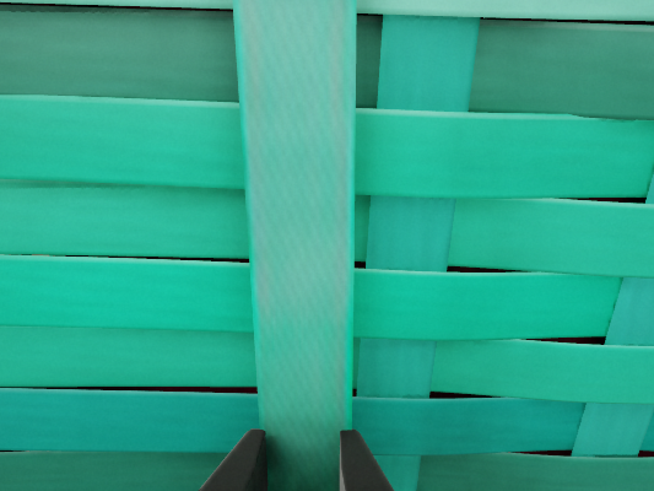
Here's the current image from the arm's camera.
<question>Estimate the camera's range to the green strip at pixel [302, 437]. [cm] Reply in plain English.</question>
<answer>The photo places the green strip at pixel [302, 437] at a depth of 11.0 cm.</answer>
<question>Estimate the camera's range to point [276, 181]. [cm] Reply in plain English.</question>
<answer>The photo places point [276, 181] at a depth of 9.1 cm.</answer>
<question>Estimate the camera's range to point [244, 31]. [cm] Reply in plain English.</question>
<answer>The photo places point [244, 31] at a depth of 8.3 cm.</answer>
<question>Estimate the camera's range to point [153, 347]. [cm] Reply in plain English.</question>
<answer>The photo places point [153, 347] at a depth of 13.8 cm.</answer>
